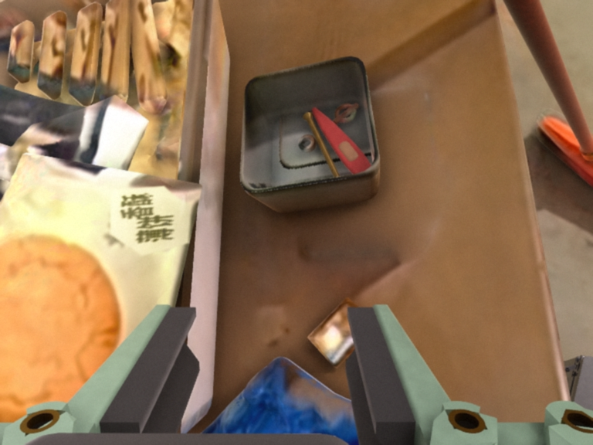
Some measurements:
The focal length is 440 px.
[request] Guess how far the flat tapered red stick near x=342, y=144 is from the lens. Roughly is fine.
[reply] 29 centimetres
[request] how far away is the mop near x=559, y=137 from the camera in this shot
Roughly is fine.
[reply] 96 centimetres
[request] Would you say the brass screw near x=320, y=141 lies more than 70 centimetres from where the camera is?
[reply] no
